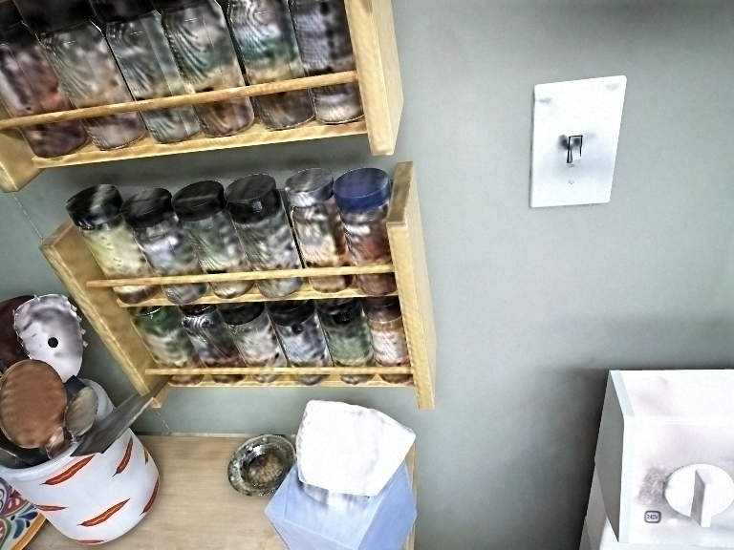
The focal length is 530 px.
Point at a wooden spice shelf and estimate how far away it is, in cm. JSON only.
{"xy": [100, 314], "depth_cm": 51.8}
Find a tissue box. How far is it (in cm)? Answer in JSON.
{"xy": [344, 482], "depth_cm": 53.5}
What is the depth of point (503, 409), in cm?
68.2
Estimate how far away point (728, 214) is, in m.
0.468
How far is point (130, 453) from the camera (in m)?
0.682
